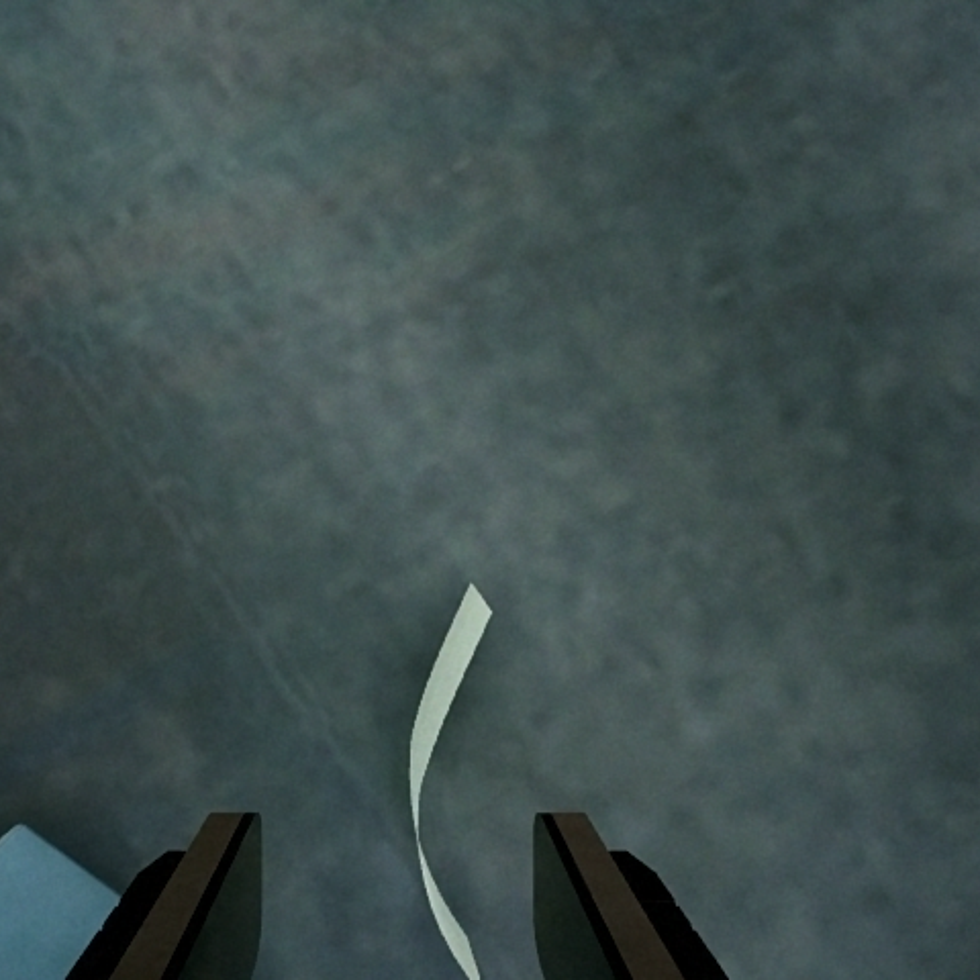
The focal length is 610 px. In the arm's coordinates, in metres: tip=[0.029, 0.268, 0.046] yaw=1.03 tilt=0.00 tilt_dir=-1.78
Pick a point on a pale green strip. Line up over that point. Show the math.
Pale green strip: pixel (439, 693)
Going straight down, the gripper lands at: (399, 772)
Offset right in the picture: about 0.008 m
Offset up in the picture: about 0.020 m
Picture right, in the arm's axes = (cos(yaw), sin(yaw)) = (cos(1.03), sin(1.03)) = (0.515, 0.857)
Picture up, in the arm's axes = (-sin(yaw), cos(yaw)) = (-0.857, 0.515)
Move = offset right * picture right + offset up * picture up = 0.008 * (0.515, 0.857) + 0.020 * (-0.857, 0.515) = (-0.013, 0.017) m
Target = tip + move = (0.029, 0.268) + (-0.013, 0.017) = (0.016, 0.285) m
Length of the move = sqrt((-0.013)^2 + 0.017^2) = 0.021 m
Lined up before the move (within 0.02 m)? 0.021 >= 0.02, so no
